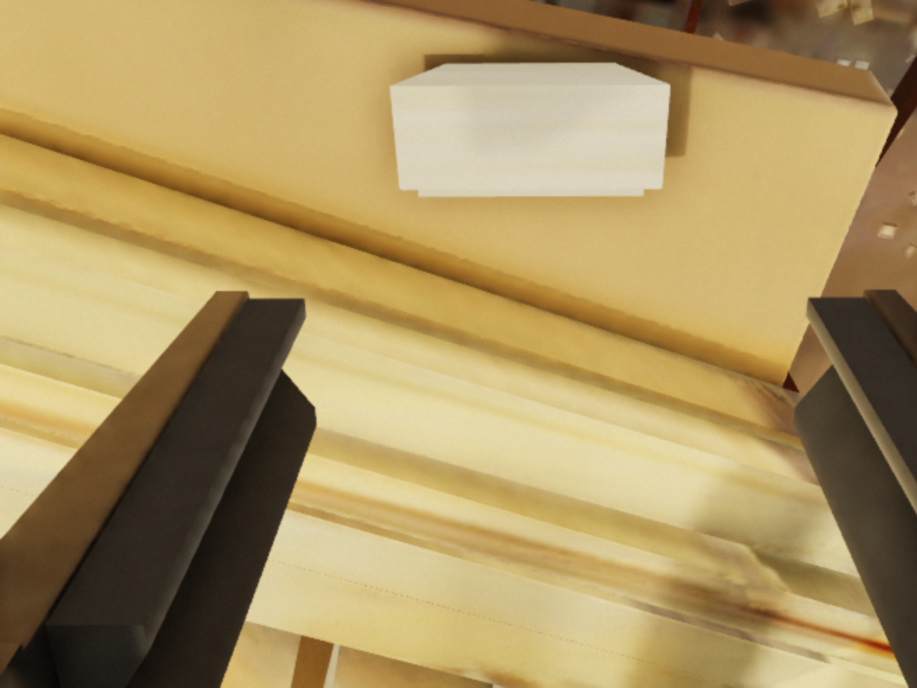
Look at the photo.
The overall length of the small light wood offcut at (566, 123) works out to 48 mm.
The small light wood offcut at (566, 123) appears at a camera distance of 181 mm.
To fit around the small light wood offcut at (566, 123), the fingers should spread 25 mm.
